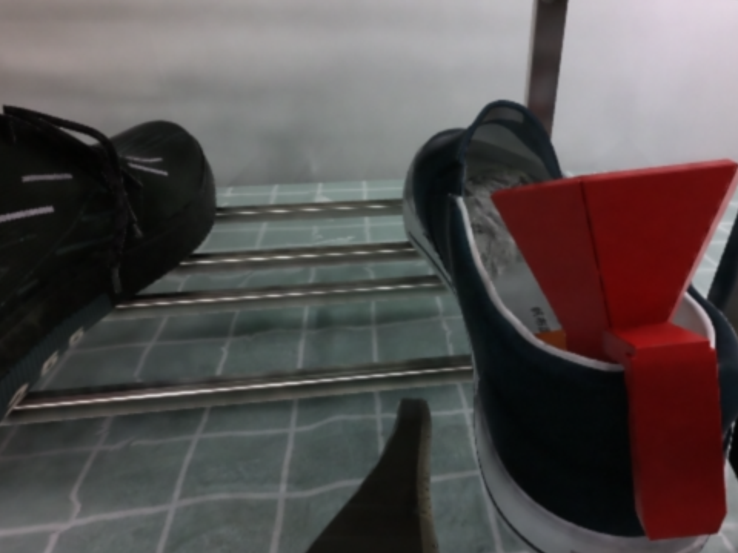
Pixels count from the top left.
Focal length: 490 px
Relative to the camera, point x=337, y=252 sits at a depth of 27.4 cm.
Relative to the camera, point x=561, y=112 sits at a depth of 50.7 cm.
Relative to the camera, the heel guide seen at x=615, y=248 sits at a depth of 8.9 cm.
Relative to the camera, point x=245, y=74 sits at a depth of 48.6 cm.
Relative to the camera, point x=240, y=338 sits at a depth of 33.2 cm.
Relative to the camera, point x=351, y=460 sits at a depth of 24.0 cm.
